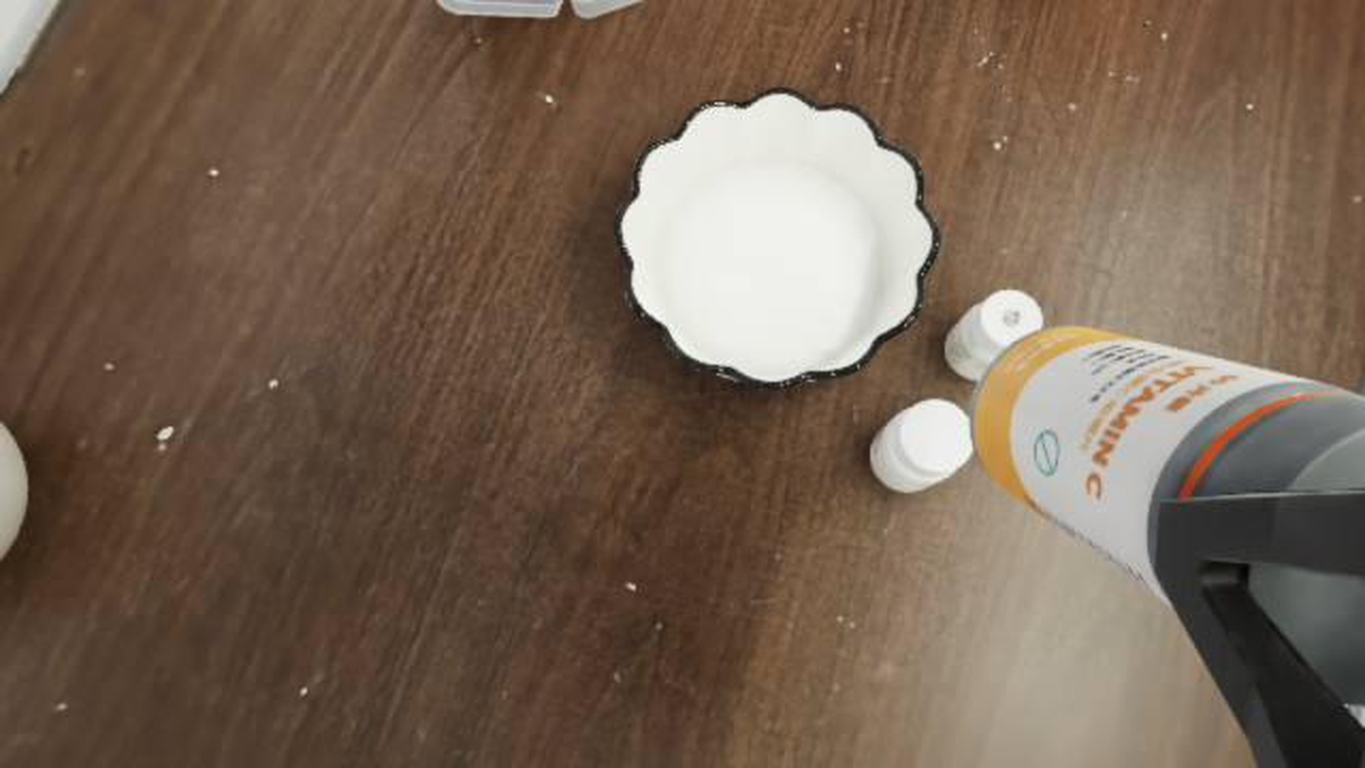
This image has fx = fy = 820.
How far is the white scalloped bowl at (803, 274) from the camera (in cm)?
36.1
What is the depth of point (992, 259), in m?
0.396
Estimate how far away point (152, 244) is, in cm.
41.8
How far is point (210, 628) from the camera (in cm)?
37.1
